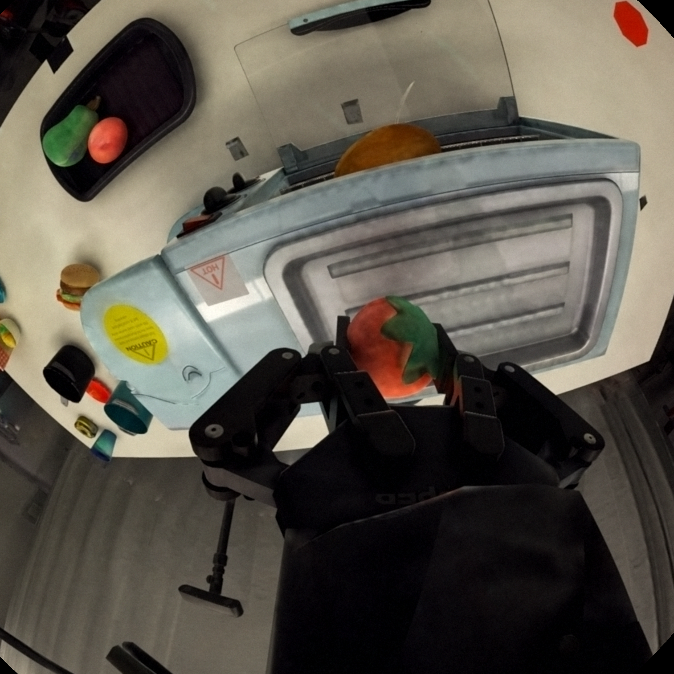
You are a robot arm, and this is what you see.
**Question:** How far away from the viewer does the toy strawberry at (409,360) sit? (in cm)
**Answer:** 12.9 cm

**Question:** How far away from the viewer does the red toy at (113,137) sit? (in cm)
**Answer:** 24.2 cm

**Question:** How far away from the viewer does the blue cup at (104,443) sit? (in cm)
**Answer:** 74.0 cm

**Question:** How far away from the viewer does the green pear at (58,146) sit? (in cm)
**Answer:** 21.8 cm

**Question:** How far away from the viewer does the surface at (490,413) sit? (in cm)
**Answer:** 8.8 cm

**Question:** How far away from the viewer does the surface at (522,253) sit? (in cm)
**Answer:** 16.9 cm

